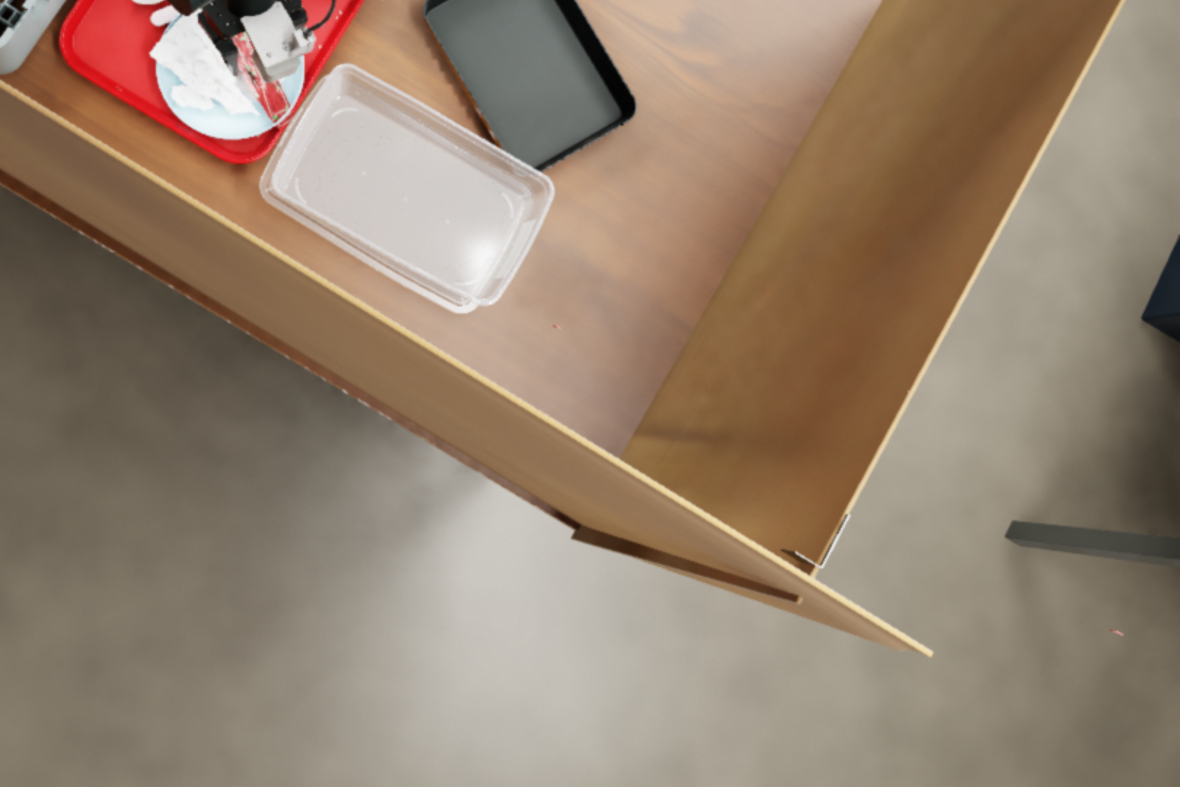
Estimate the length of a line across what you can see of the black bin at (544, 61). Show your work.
Physical span ≈ 18.4 cm
Edges: (467, 95), (589, 22)
Apparent span = √((589 - 467)² + (95 - 22)²) = 142 px
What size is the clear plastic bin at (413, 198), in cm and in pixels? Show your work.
Physical span ≈ 32.2 cm
Edges: (299, 122), (529, 249)
Apparent span = √((529 - 299)² + (249 - 122)²) = 263 px
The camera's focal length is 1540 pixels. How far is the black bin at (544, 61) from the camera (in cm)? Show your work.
Distance = focal length · physical span / apparent span = 1540 · 18.4 / 142 = 199.5 cm
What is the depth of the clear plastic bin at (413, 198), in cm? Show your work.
Distance = focal length · physical span / apparent span = 1540 · 32.2 / 263 = 188.5 cm
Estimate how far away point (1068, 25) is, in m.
1.435
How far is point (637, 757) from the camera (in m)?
2.706
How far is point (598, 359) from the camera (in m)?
1.990
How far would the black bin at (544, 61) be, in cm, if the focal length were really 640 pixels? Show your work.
Distance = focal length · physical span / apparent span = 640 · 18.4 / 142 = 82.9 cm
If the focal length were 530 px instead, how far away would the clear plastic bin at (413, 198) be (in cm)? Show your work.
Distance = focal length · physical span / apparent span = 530 · 32.2 / 263 = 64.9 cm
